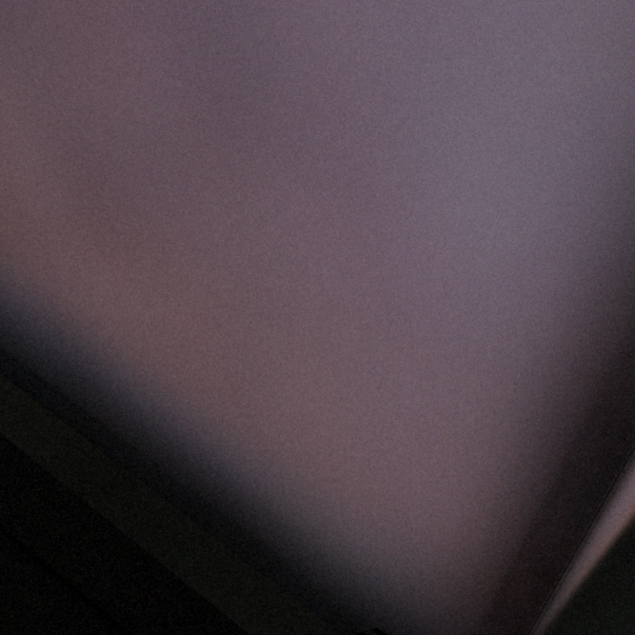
Prompt: depth of the point at (x=504, y=62)
Response: 75.9 cm

Prompt: Please give distance of the point at (x=269, y=534) from the point at (x=58, y=158).
Response: 33.4 cm

Prompt: From this vantage point, how far off is the point at (x=172, y=253)?
Response: 103.1 cm

Prompt: Next, the distance between the point at (x=504, y=62) and the point at (x=411, y=515).
Response: 38.0 cm

Prompt: What's the distance to the point at (x=295, y=53) from the camera position?
Response: 84.9 cm

Prompt: Tell me if the point at (x=157, y=605) is nearer to the camera than 200 cm.
Response: yep

Prompt: Is the point at (x=58, y=158) less than 60 cm away from where the picture was taken?
Response: nope

